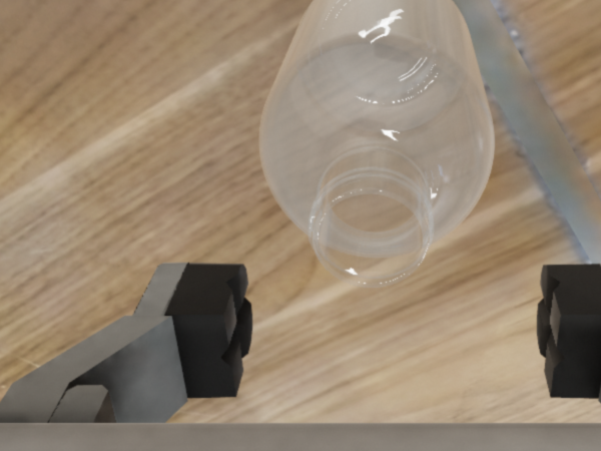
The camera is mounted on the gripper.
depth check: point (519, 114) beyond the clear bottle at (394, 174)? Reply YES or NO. YES
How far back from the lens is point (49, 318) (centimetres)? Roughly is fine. 36 centimetres, roughly.
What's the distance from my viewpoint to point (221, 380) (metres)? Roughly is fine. The depth is 0.13 metres.
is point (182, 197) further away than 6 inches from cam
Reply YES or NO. YES
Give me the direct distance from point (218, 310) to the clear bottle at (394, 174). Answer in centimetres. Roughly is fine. 5 centimetres
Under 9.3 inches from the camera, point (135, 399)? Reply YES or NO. YES
